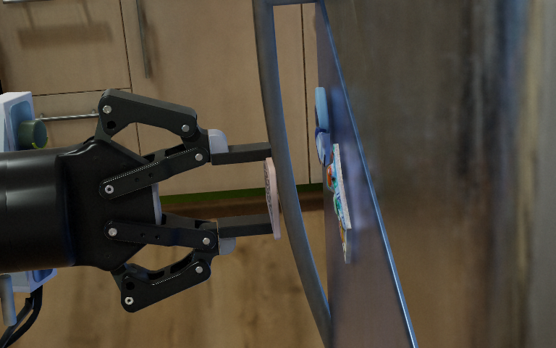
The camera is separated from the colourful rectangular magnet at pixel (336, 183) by 90 centimeters.
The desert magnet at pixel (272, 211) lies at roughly 66 centimeters from the camera.
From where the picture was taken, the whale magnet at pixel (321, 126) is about 99 centimeters away.
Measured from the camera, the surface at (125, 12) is 261 centimeters away.
